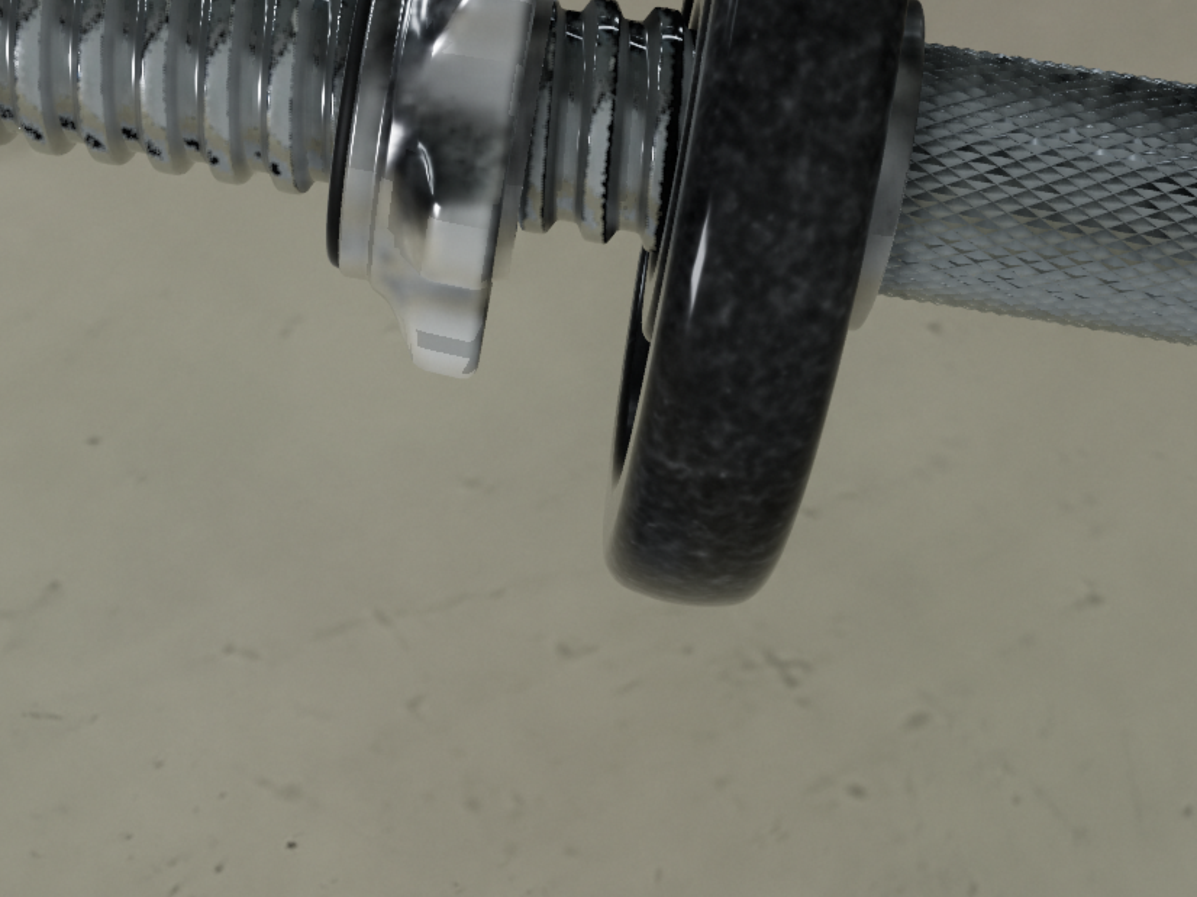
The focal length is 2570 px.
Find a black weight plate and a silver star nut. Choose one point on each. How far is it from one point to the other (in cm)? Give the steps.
Black weight plate: at (716, 287), depth ≈ 22.0 cm
Silver star nut: at (412, 167), depth ≈ 24.3 cm
Difference in the image plane ≈ 2.9 cm
Depth difference = 24.3 - 22.0 = 2.3 cm
Total distance = sqrt(difference in the image plane^2 + depth difference^2) = sqrt(2.9^2 + 2.3^2) = 3.7 cm
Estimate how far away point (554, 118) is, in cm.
25.2
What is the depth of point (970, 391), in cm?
50.4
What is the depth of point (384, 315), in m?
0.510
